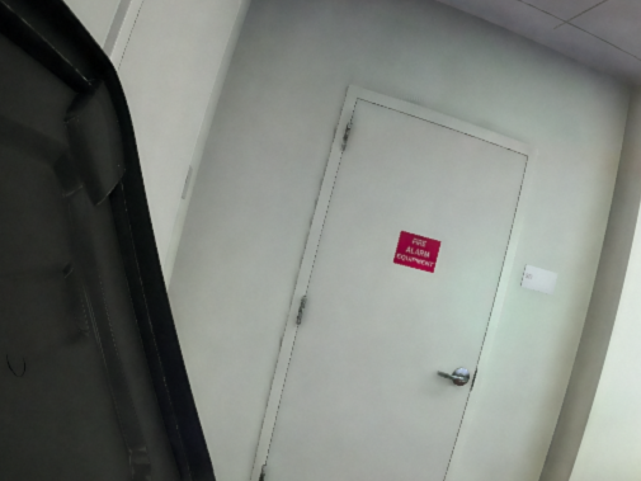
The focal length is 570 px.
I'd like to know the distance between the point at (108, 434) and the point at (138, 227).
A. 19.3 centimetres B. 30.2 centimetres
A
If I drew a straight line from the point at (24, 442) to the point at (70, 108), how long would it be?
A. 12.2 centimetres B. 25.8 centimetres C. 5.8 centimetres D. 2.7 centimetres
B
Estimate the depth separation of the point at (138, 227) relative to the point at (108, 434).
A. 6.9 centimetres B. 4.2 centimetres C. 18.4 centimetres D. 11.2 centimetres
D
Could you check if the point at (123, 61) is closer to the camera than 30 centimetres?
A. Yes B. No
B
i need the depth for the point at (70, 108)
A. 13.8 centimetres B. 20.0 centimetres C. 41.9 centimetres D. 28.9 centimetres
C
